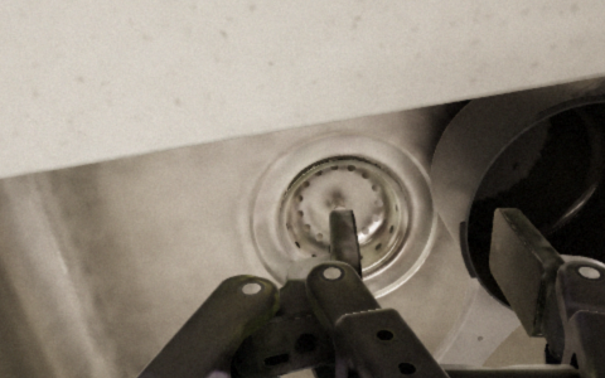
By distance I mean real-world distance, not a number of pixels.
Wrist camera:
Compute the norm of the vector from pixel (212, 77) to pixel (367, 29). Roughly is fine. Say it as you would aloud.

Two inches

what depth is pixel (100, 352) at
Roughly is fine. Say it as you would aloud.

Fourteen inches

Compare the depth of pixel (98, 309) and pixel (212, 77). Which is farther?

Pixel (98, 309)

